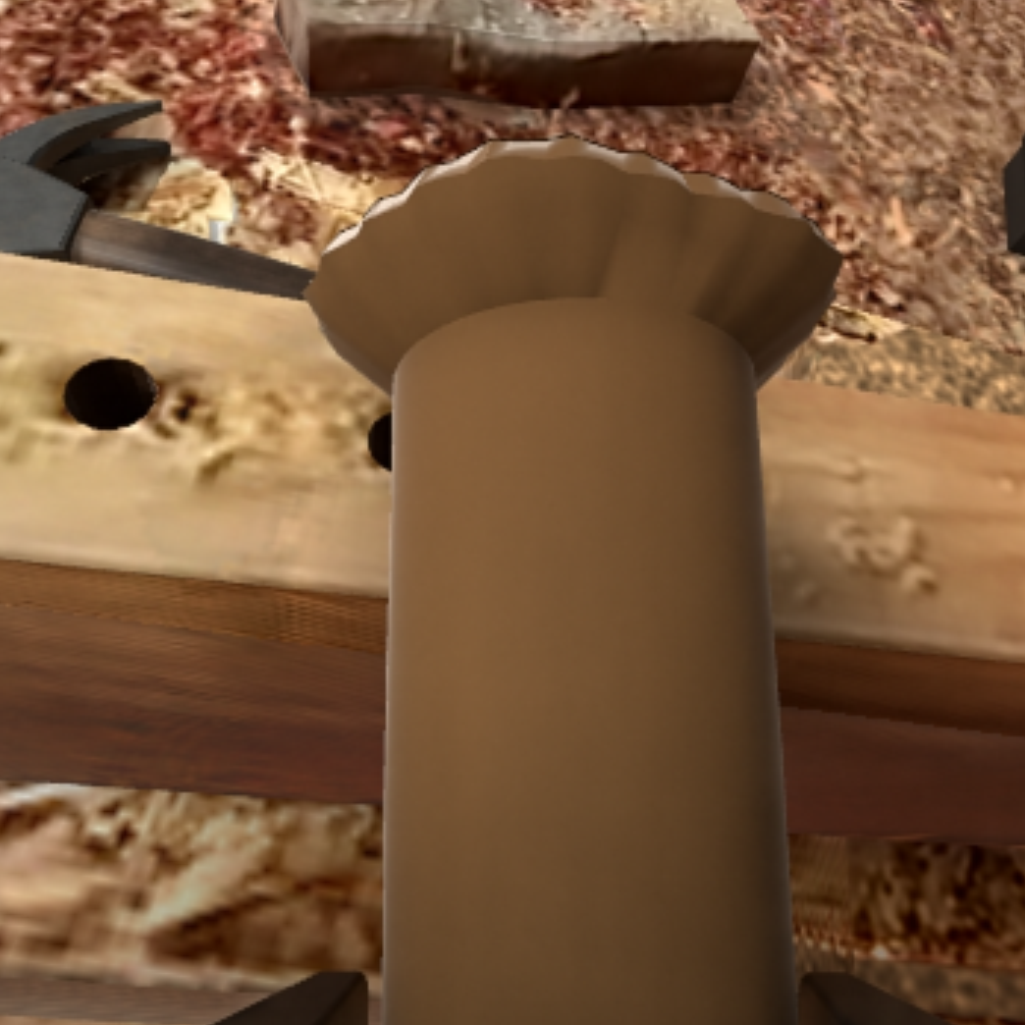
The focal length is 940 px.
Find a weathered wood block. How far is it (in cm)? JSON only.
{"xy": [617, 33], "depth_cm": 42.4}
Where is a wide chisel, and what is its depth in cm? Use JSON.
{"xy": [602, 999], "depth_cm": 6.0}
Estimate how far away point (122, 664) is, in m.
0.13
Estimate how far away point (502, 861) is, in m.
0.06
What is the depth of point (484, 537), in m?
0.07
